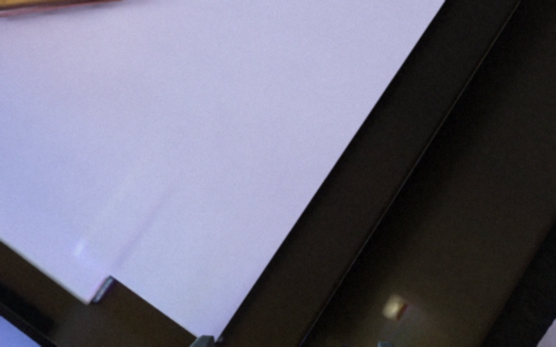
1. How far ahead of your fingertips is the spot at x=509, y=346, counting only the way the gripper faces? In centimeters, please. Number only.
4.7
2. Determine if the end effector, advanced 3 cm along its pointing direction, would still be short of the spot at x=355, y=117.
Yes.
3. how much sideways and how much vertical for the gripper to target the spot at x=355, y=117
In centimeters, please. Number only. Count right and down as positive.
(+1.6, -3.9)
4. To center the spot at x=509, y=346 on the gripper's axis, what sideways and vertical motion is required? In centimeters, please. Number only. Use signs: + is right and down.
(+7.3, +3.8)
